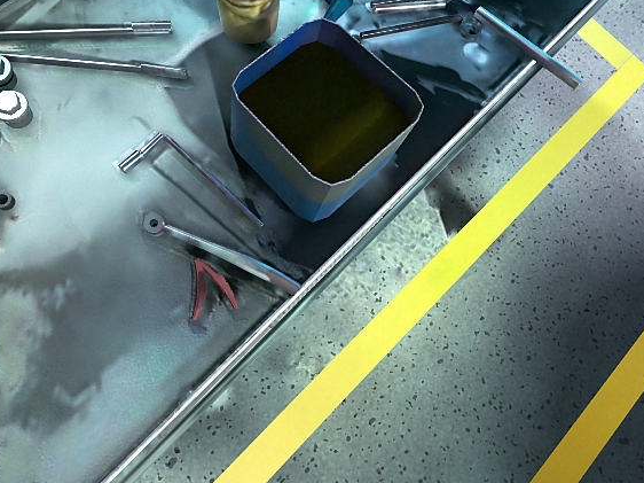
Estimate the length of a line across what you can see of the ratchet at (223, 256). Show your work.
Real span: about 19.8 cm
Edge pixels: (144, 220), (297, 290)
Span in the image = sqrt((297 - 144)^2 + (290 - 220)^2) = 168 px
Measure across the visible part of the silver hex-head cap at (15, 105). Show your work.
Real span: about 3.9 cm
Edge pixels: (1, 120), (25, 96)
Span in the image = sqrt((25 - 1)^2 + (120 - 96)^2) = 34 px
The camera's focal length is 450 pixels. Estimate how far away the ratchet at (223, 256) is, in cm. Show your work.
Depth = focal length * real span / span in the image = 450 * 19.8 / 168 = 53.0 cm
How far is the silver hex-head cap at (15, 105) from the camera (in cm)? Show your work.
Depth = focal length * real span / span in the image = 450 * 3.9 / 34 = 51.6 cm
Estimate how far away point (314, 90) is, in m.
0.52
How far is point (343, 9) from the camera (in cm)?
63.7
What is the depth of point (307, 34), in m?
0.52
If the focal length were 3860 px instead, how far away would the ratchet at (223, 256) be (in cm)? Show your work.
Depth = focal length * real span / span in the image = 3860 * 19.8 / 168 = 454.9 cm
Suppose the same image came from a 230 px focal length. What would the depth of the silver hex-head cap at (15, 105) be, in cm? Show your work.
Depth = focal length * real span / span in the image = 230 * 3.9 / 34 = 26.4 cm
